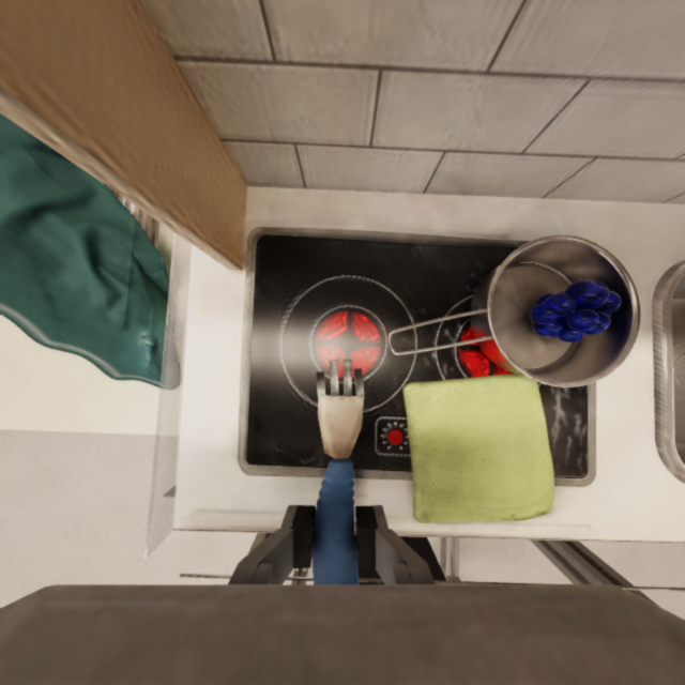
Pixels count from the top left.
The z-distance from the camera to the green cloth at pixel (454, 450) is 16 cm.
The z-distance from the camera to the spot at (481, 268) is 17 cm.
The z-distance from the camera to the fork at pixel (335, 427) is 11 cm.
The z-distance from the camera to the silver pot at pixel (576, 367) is 15 cm.
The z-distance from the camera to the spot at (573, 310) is 14 cm.
